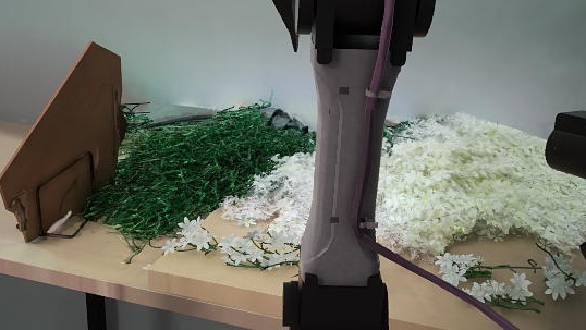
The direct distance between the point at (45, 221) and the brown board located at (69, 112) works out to 17.8 centimeters.
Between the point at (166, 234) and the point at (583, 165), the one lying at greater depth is the point at (166, 234).
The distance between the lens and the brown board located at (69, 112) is 105.8 centimeters.
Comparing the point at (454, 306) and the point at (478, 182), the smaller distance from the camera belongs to the point at (454, 306).
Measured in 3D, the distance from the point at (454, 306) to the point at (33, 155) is 64.4 centimeters.
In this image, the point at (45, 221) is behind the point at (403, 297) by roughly 20.0 centimeters.
